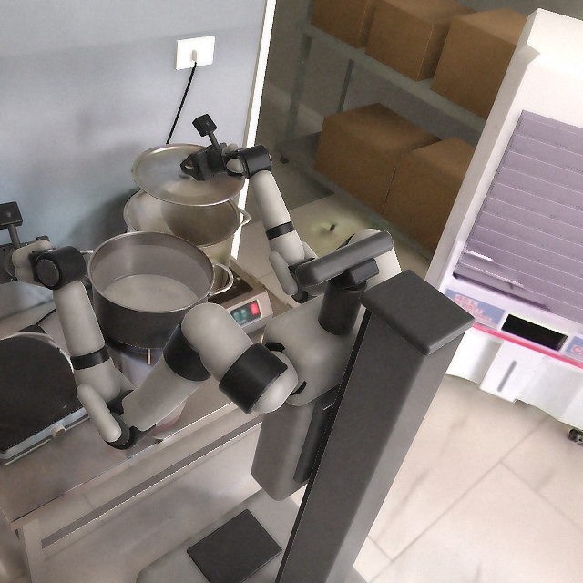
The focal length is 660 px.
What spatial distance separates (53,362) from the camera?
170.6cm

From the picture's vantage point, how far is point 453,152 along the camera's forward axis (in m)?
2.980

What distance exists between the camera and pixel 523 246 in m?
2.015

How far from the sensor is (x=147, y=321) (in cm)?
135.4

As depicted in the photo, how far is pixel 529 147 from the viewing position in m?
1.840

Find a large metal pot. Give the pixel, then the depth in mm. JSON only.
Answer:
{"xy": [124, 274], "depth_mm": 1453}

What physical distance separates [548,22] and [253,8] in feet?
2.897

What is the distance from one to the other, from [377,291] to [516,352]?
1510 mm

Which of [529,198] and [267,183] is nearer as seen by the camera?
[267,183]

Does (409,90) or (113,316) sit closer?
(113,316)

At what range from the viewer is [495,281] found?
211.9cm

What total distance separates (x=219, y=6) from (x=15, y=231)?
87.9cm

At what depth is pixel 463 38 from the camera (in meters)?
2.499

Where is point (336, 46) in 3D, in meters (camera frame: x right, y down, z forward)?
(0.199, -1.082, 2.917)

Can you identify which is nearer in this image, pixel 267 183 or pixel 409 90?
pixel 267 183

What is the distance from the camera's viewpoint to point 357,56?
2850 millimetres

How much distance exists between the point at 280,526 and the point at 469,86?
1.777 m

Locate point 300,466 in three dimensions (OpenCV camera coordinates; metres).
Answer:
(0.015, 0.314, 1.181)
